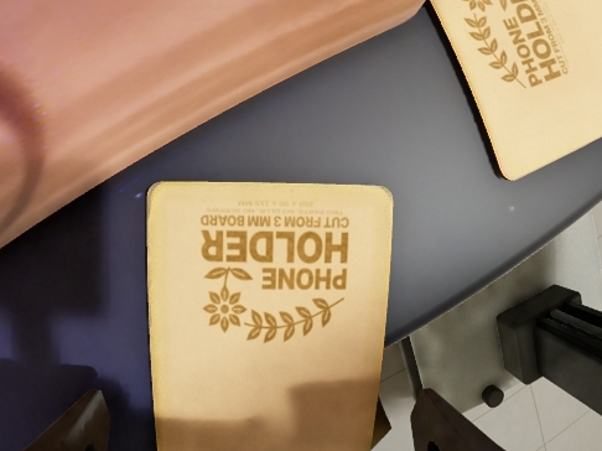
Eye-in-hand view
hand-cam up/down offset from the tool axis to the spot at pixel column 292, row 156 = 2.3 in up
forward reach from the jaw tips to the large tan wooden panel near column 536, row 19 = 2.2 in
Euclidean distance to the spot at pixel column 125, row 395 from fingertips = 1.7 in
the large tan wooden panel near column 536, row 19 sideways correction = 3.6 in to the right
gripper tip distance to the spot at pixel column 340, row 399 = 1.0 in
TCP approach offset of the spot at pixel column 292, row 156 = 1.5 in
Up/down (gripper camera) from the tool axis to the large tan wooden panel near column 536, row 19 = up
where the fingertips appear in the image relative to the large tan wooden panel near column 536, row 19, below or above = below
